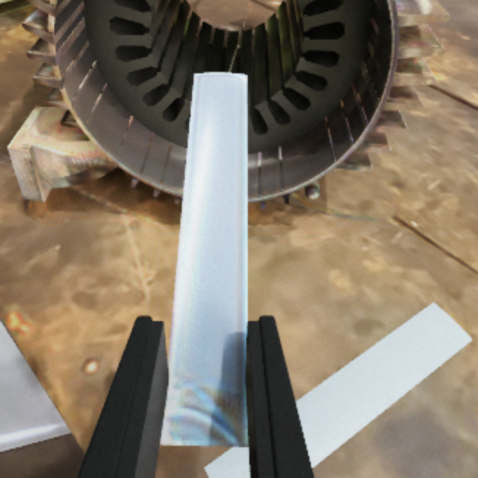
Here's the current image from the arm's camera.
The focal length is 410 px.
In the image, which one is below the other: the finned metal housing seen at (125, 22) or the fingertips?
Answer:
the fingertips
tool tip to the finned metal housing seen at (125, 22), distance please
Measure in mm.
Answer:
166
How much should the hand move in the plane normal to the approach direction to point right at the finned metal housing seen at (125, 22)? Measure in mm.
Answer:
left: 44 / up: 72
